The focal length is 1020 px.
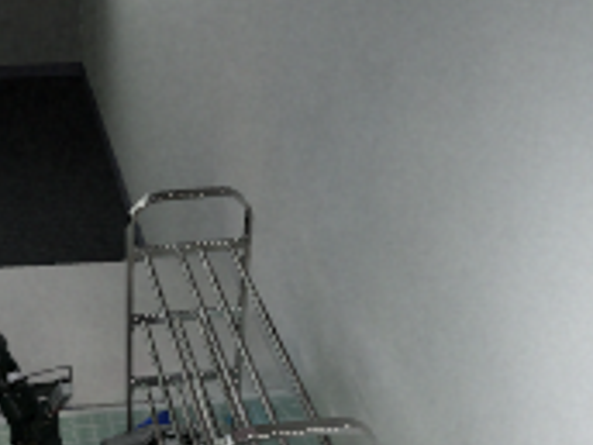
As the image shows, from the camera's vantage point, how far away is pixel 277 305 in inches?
93.67

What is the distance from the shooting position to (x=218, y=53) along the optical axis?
9.035ft

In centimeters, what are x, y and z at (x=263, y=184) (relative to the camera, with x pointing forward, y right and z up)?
(242.2, -8.2, 8.7)

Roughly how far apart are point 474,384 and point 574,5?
535 millimetres

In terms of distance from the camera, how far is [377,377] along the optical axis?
1.818 metres

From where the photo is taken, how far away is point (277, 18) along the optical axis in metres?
2.234

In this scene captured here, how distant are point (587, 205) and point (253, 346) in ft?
4.529

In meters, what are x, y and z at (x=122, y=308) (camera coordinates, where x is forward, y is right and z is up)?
(2.571, -0.443, -0.221)

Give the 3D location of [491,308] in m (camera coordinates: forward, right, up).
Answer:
(1.419, 0.246, -0.115)

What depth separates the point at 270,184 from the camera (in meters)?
2.367

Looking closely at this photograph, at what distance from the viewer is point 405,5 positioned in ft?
5.304

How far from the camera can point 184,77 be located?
3.206 m

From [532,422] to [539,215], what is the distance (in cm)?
25.8

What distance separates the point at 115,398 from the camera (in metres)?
2.247

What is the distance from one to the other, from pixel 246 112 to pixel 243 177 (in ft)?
0.566

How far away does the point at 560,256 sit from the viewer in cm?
125.8
